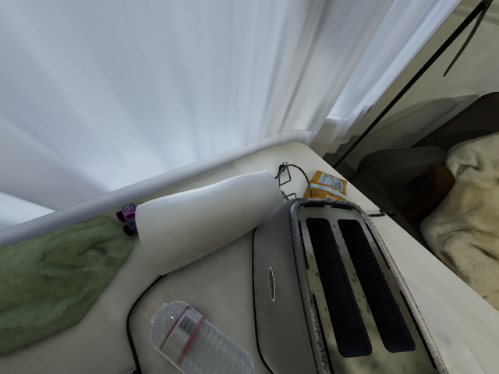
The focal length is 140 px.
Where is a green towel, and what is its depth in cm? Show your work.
Position in the image: (30, 273)
Edges: (46, 233), (75, 324)
Size in pixels = sqrt((75 - 46)^2 + (324 - 233)^2) = 96 px
Physical size: about 17.6 cm
Distance from the camera = focal length * physical size / size in pixels = 140 * 17.6 / 96 = 25.7 cm
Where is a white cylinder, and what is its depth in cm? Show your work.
Position in the image: (194, 220)
Edges: (141, 243), (279, 188)
Size in pixels = sqrt((279 - 141)^2 + (243 - 188)^2) = 149 px
Physical size: about 27.0 cm
Distance from the camera = focal length * physical size / size in pixels = 140 * 27.0 / 149 = 25.4 cm
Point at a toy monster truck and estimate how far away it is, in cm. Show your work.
Position in the image: (128, 214)
Edges: (126, 205), (126, 233)
Size in pixels = 233 - 205 = 28 px
Physical size: about 6.1 cm
Distance from the camera = focal length * physical size / size in pixels = 140 * 6.1 / 28 = 30.5 cm
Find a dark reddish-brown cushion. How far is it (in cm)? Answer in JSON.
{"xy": [431, 200], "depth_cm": 77.5}
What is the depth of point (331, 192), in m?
0.43
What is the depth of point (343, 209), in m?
0.22
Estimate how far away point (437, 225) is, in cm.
73.8
